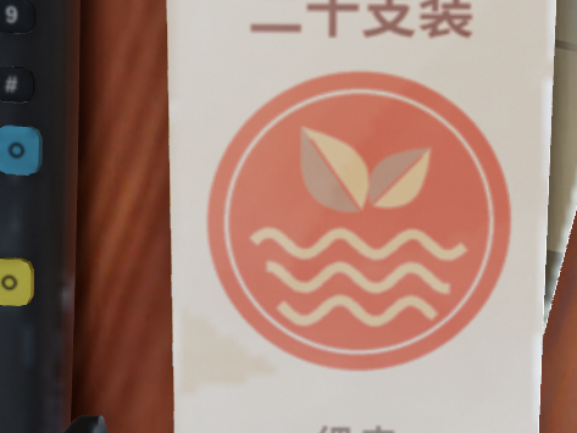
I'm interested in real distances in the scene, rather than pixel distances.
**Question:** If I drew a straight line from the spot at (x=437, y=333) to the spot at (x=331, y=331), how long would it be?
**Answer:** 1.6 cm

**Question:** Need depth of the spot at (x=203, y=99) from the camera.
**Answer:** 12.0 cm

**Question:** Depth reading at the spot at (x=203, y=133)?
**Answer:** 12.1 cm

**Question:** The spot at (x=329, y=103) is how far from the camera?
**Answer:** 11.9 cm

**Question:** Based on this photo, what's the distance between the spot at (x=329, y=103) and the spot at (x=278, y=309)?
**Answer:** 3.1 cm

**Question:** Does the spot at (x=331, y=331) fall at a range of less than 20 cm from the camera? Return a boolean.
**Answer:** true

**Question:** Give the depth of the spot at (x=273, y=17) relative to the camera.
**Answer:** 11.7 cm

